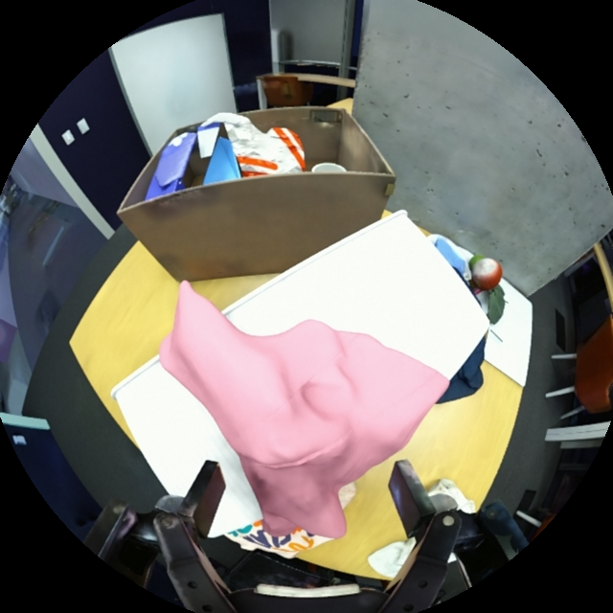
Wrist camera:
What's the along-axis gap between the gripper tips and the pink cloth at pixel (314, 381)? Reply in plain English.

2.8 centimetres more.

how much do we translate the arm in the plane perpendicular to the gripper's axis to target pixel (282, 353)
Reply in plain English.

The offset is 1.4 centimetres left and 5.6 centimetres up.

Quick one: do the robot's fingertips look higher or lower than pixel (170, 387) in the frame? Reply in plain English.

The robot's fingertips are lower in the frame.

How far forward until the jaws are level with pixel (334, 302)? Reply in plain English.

Close to 8.8 centimetres.

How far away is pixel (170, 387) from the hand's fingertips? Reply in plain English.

Estimated at 12.2 centimetres.

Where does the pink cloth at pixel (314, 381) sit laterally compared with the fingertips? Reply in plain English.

Just about 0.4 centimetres right.

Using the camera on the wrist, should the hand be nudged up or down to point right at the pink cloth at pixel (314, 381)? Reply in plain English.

Up, in the image.

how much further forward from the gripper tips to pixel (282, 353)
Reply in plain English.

Approx. 2.8 centimetres.

